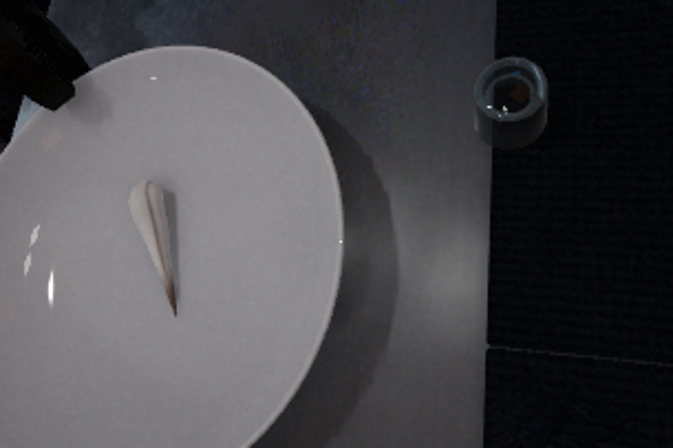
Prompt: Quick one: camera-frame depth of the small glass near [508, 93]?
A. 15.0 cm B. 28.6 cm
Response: B

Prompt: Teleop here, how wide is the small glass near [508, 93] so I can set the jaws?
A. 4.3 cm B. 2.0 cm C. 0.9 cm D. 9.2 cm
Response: A

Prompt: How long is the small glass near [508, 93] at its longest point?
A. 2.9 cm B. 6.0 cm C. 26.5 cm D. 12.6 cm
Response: B

